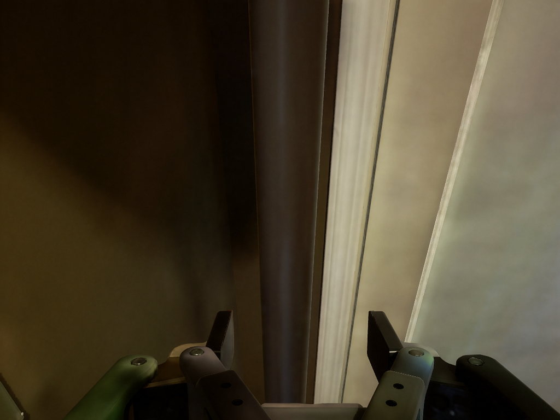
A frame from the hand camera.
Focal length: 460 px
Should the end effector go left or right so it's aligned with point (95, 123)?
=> left
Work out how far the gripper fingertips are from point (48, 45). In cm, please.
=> 29.3
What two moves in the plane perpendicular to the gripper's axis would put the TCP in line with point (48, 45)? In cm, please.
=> left: 18.5 / up: 14.9
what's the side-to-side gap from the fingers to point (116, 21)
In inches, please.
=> left: 6.3
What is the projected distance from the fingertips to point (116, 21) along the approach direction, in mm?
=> 255
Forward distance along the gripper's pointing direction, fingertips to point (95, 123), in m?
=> 0.232
